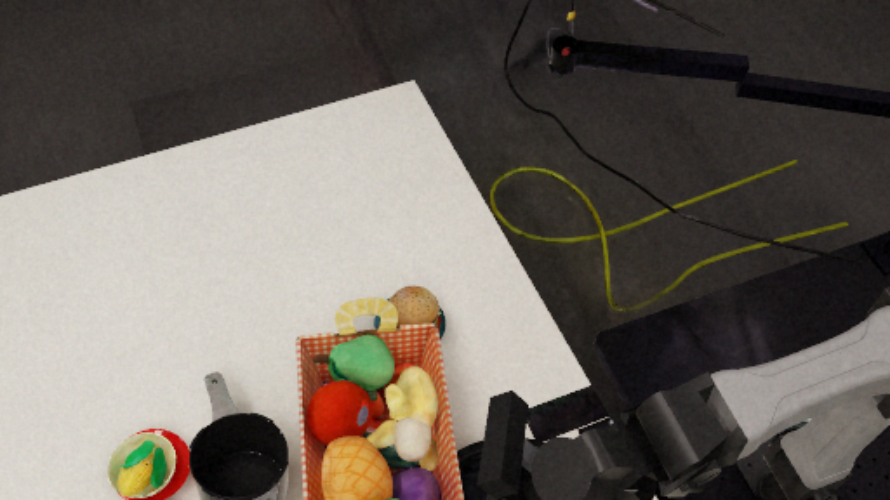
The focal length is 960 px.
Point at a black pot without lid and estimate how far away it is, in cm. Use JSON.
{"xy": [225, 453], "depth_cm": 120.9}
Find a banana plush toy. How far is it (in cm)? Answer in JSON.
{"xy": [423, 398], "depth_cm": 115.9}
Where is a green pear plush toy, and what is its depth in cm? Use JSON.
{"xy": [362, 360], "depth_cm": 117.3}
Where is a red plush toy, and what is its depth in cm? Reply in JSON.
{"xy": [346, 400], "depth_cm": 114.6}
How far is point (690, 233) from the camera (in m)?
2.419
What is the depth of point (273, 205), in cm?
144.2
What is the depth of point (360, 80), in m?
2.646
